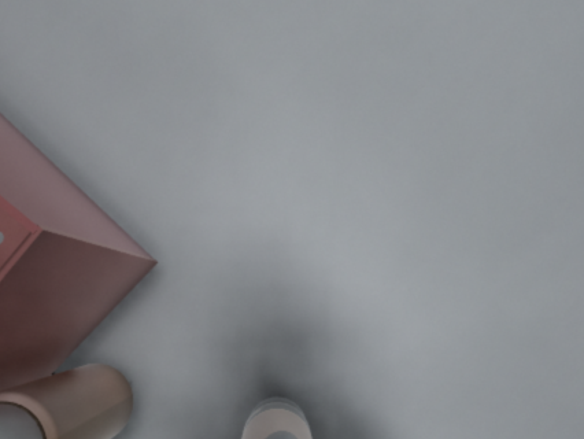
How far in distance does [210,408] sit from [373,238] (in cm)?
9.7

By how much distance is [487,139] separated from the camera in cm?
25.0

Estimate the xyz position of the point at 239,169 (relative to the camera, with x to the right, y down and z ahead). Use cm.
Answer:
(-2.2, -2.1, 24.9)

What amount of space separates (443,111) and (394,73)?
2.7cm

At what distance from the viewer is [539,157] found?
24.8 cm

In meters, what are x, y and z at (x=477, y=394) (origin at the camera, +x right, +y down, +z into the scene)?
(0.076, 0.071, 0.235)

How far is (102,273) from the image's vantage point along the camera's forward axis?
0.633 feet

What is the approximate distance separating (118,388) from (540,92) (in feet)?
0.699

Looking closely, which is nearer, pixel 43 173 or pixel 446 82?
pixel 43 173

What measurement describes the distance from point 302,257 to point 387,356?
53 millimetres

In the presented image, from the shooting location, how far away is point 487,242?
0.244 metres

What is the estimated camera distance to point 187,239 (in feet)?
0.803

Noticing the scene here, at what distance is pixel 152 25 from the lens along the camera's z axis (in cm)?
25.8

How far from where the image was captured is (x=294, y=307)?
24.0 centimetres

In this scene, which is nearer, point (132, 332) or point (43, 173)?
point (43, 173)

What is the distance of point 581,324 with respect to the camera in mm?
238

